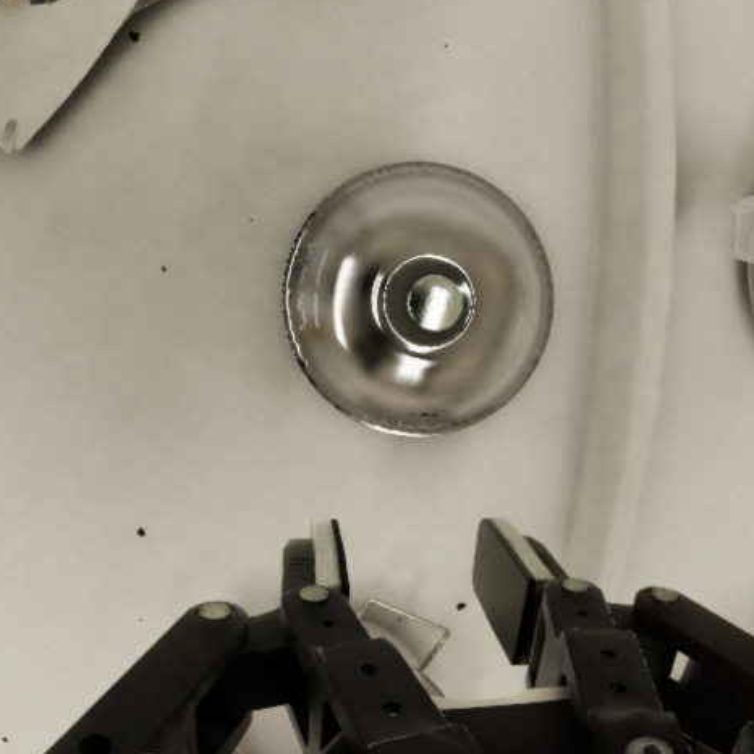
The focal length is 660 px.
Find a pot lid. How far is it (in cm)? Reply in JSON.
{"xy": [364, 283], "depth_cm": 20.7}
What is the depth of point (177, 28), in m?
0.194
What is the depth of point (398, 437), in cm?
23.3
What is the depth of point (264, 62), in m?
0.198
